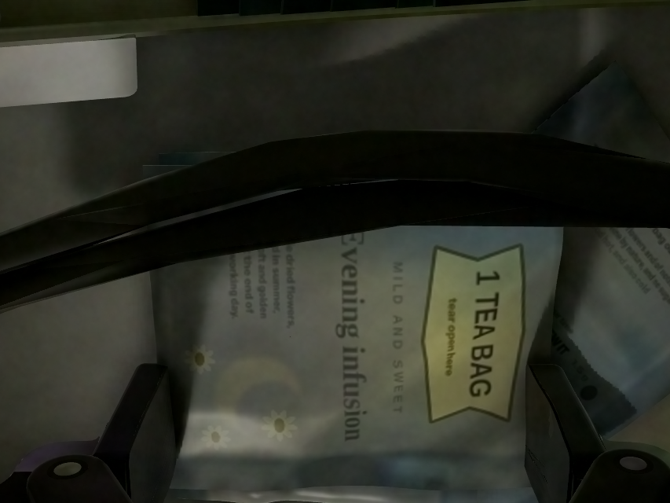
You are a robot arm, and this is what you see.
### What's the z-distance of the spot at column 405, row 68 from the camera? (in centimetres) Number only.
17.1

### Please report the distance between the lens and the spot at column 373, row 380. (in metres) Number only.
0.168

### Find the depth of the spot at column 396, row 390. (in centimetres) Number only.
17.0

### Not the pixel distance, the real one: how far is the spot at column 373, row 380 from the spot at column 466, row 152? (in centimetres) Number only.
10.0

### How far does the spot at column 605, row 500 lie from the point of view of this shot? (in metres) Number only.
0.120

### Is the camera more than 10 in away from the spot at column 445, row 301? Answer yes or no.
No

